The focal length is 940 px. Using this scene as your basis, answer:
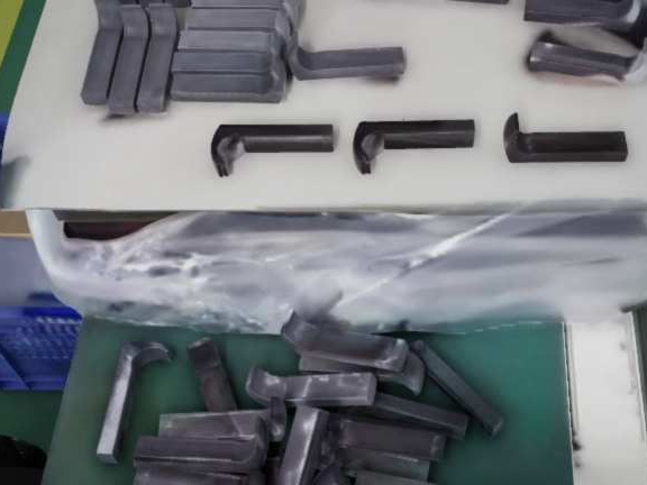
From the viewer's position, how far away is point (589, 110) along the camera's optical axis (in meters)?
0.760

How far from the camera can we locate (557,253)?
2.394 feet

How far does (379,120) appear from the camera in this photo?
30.24 inches

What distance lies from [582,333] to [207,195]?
0.319 metres

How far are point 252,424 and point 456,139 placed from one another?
0.889ft

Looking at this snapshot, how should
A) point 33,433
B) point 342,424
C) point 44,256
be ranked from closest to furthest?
point 342,424, point 44,256, point 33,433

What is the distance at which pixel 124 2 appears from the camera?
0.852 meters

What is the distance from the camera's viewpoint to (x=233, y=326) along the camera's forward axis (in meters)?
0.775

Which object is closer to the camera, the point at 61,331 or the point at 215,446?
the point at 215,446

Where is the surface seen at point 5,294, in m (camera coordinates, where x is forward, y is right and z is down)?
(1.477, -0.492, 0.081)

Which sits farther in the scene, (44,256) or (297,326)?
(44,256)

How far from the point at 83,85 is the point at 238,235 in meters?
0.183

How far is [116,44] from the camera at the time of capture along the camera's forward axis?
2.672 ft

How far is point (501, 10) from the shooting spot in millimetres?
827

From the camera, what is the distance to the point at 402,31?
820mm

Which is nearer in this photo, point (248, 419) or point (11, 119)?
point (248, 419)

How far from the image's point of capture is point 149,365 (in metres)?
0.765

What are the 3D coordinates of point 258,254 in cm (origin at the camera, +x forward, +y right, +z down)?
(76.4, -5.2, 1.0)

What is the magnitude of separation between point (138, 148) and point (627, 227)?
1.283 ft

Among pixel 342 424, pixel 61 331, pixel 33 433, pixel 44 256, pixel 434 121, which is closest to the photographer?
pixel 342 424

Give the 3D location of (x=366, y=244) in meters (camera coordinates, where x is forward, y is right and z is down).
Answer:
(0.747, 0.034, 0.001)

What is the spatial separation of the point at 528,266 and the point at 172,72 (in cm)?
33.6

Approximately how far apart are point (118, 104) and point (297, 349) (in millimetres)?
249
